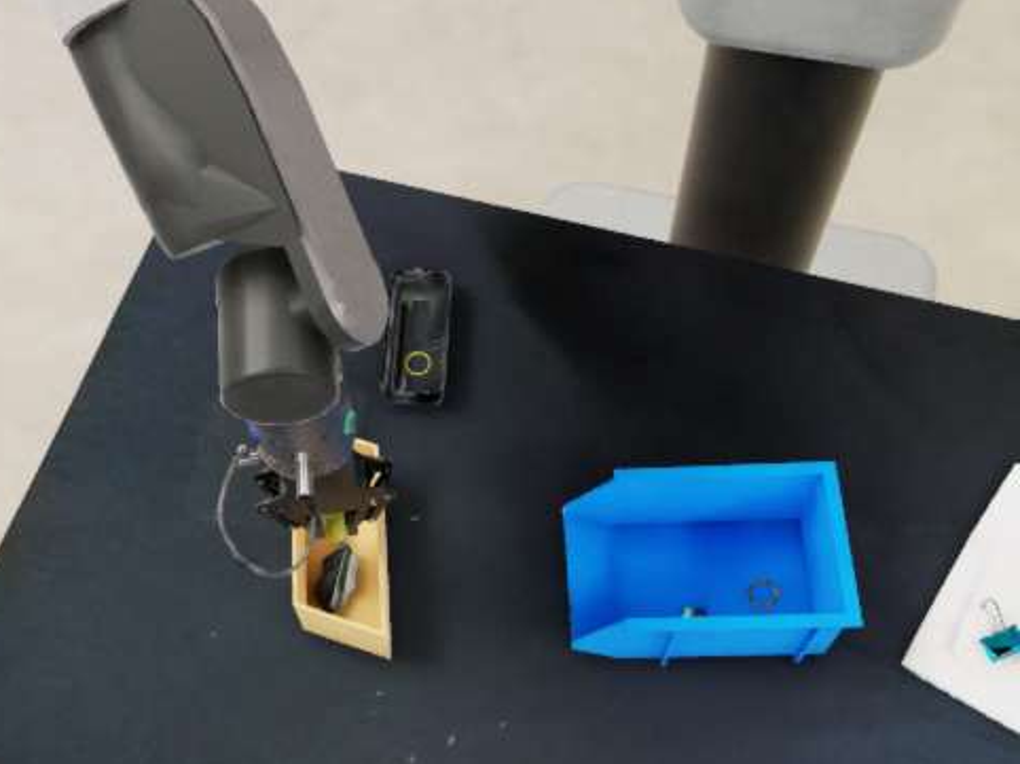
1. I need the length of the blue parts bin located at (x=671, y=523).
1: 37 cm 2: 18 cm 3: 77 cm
2
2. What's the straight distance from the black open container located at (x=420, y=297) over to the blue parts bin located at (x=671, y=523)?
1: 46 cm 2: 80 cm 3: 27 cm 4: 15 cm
3
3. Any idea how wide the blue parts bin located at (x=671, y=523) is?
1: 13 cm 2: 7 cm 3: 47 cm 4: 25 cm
1
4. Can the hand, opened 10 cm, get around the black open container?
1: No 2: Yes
2
